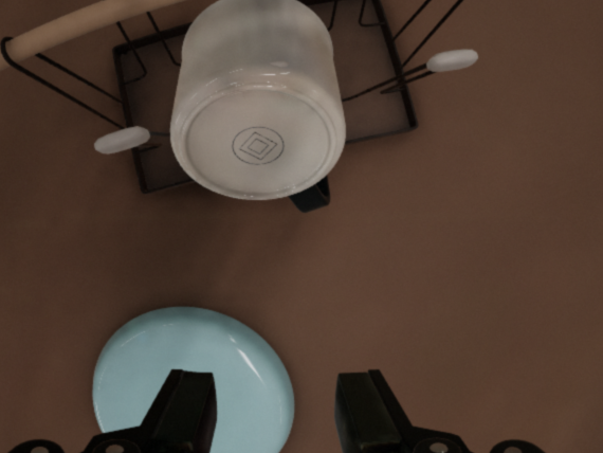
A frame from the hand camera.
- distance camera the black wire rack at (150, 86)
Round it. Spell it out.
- Thirty-two centimetres
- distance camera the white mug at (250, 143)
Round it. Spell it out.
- Nineteen centimetres
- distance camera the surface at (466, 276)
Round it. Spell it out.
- Thirty-five centimetres
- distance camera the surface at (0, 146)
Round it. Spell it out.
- Thirty-one centimetres
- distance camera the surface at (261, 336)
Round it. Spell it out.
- Thirty-four centimetres
